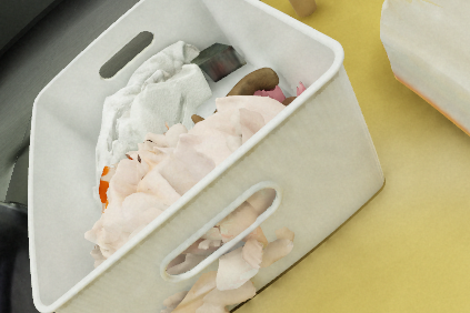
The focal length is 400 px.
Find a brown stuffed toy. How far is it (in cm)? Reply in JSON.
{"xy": [251, 79], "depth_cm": 43.0}
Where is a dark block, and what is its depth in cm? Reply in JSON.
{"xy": [212, 57], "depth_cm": 54.7}
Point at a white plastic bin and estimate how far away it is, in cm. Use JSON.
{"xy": [326, 150], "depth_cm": 27.4}
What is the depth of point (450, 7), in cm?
24.4
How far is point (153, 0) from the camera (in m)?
0.523
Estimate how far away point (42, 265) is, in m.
0.270
